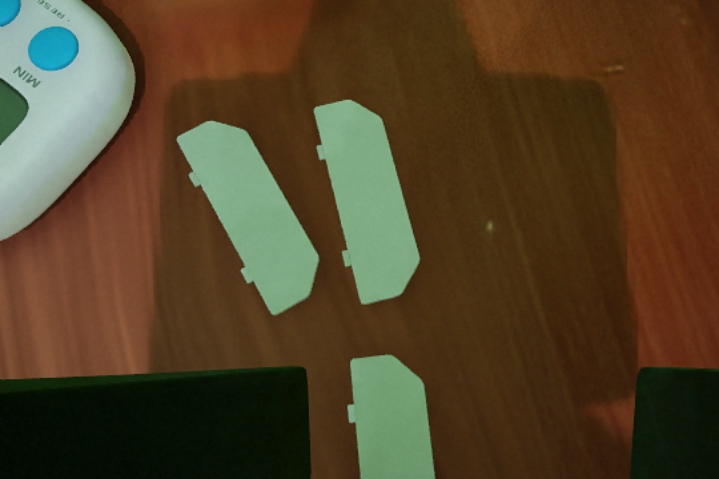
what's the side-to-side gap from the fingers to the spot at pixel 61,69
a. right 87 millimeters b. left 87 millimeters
b
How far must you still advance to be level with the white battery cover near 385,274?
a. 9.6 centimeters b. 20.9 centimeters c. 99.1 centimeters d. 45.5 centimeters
a
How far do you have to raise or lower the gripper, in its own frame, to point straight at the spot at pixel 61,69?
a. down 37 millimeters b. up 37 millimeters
b
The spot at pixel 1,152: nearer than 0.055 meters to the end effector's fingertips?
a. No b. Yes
a
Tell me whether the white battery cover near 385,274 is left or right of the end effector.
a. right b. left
b
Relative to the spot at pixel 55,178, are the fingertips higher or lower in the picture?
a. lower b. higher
a
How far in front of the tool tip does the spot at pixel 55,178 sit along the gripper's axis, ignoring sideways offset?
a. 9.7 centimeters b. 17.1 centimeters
a
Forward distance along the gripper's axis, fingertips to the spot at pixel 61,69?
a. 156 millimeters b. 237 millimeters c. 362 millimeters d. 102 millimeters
d
